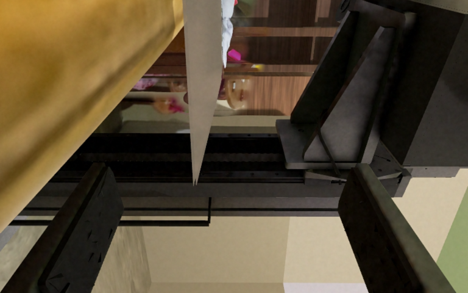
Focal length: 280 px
**Question:** How far forward along the tool axis does pixel (191, 177) sit relative to the gripper's fingertips?
**Answer:** That'd be 25.4 cm.

**Question:** Are my finger tips less than 31 cm off from pixel (402, 186)? True or false?
**Answer:** False.

**Question:** How far off is pixel (393, 34) from the hand's fingertips?
**Answer:** I estimate 32.6 cm.

**Question:** Is pixel (191, 177) leftwards compared to the claw? True or false?
**Answer:** True.

